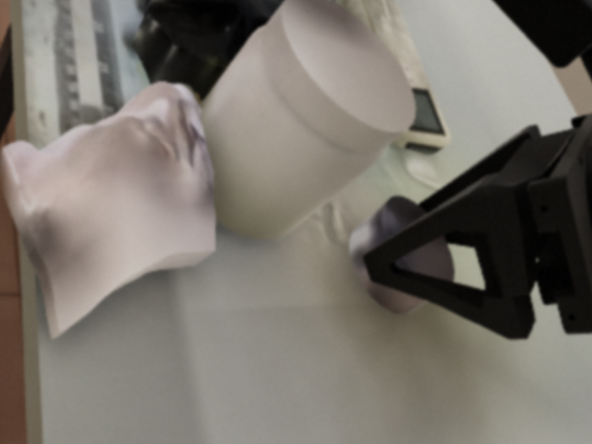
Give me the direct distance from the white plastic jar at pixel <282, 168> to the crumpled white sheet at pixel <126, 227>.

64 mm.

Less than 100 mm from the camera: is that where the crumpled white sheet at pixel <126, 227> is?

No.

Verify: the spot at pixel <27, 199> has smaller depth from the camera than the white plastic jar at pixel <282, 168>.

Yes.

